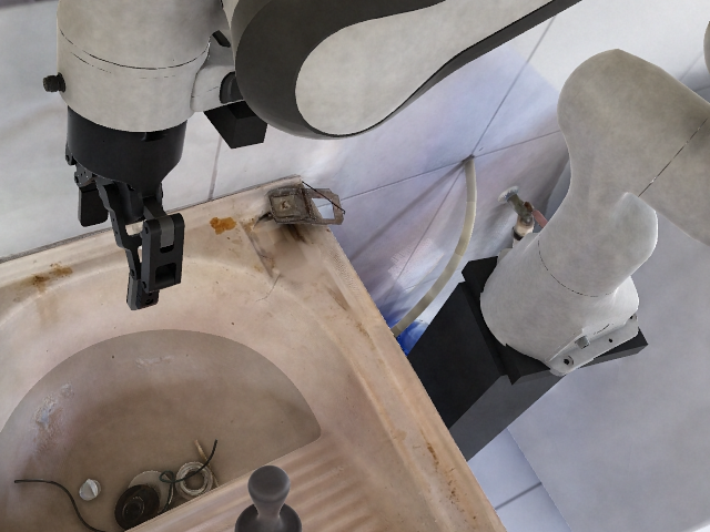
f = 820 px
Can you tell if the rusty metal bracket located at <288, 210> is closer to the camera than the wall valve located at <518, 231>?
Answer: Yes.
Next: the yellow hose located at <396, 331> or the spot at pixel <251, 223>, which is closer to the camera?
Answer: I'd say the spot at pixel <251, 223>.
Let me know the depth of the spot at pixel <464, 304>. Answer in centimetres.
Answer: 110.2 cm.
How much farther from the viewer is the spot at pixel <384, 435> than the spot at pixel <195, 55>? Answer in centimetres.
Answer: 50.1 cm farther.
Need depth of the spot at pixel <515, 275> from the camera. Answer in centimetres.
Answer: About 100.7 cm from the camera.
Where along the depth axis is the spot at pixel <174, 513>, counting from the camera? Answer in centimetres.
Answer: Its depth is about 95.8 cm.
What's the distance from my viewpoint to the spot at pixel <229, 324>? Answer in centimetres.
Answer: Around 109.0 cm.
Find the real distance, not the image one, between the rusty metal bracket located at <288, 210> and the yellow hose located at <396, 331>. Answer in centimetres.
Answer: Around 41.8 cm.
